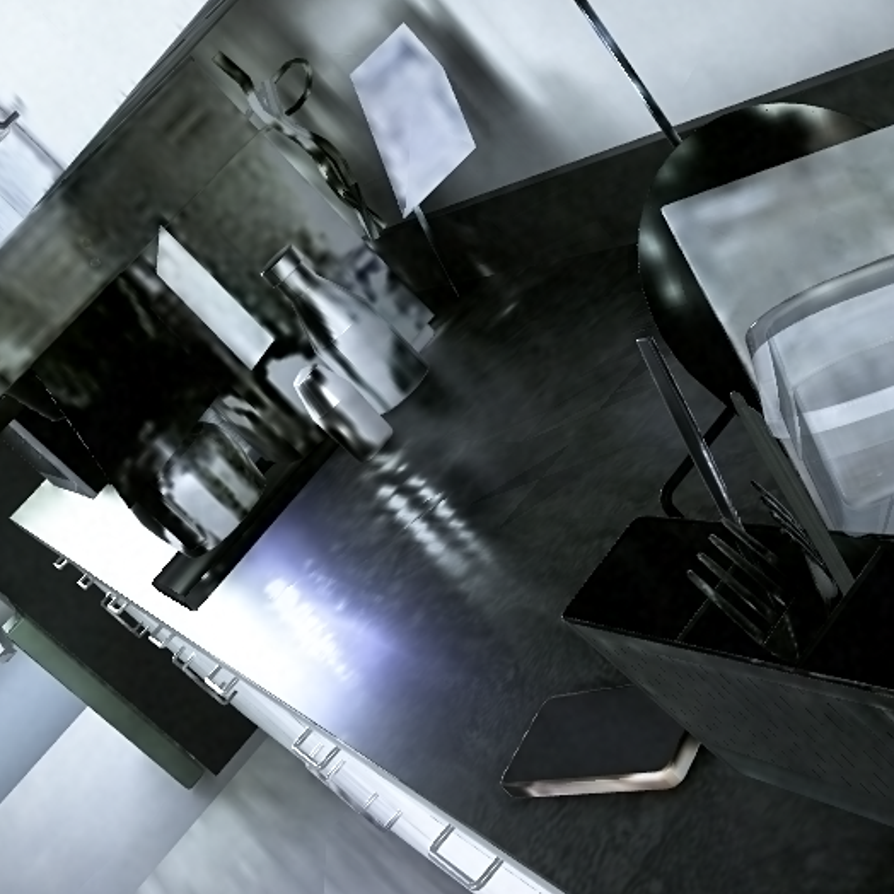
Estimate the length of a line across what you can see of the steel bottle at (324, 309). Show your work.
Real span ~ 22.4 cm
Opposite edges: (272, 257), (409, 393)
Apparent span = sqrt((409 - 272)**2 + (393 - 257)**2) = 193 px
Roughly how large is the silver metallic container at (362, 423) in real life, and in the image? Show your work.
Real span ~ 12.6 cm
Opposite edges: (301, 370), (381, 450)
Apparent span = sqrt((381 - 301)**2 + (450 - 370)**2) = 113 px
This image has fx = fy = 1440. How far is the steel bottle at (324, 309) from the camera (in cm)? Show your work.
Distance from the camera = focal length * real span / apparent span = 1440 * 22.4 / 193 = 167.1 cm
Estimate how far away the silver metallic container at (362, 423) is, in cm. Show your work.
Distance from the camera = focal length * real span / apparent span = 1440 * 12.6 / 113 = 160.6 cm
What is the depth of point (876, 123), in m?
1.08
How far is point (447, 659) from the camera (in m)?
1.09
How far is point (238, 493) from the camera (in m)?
1.75
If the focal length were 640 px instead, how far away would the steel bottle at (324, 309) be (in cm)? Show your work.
Distance from the camera = focal length * real span / apparent span = 640 * 22.4 / 193 = 74.3 cm
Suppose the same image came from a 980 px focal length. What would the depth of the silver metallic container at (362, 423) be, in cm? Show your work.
Distance from the camera = focal length * real span / apparent span = 980 * 12.6 / 113 = 109.3 cm
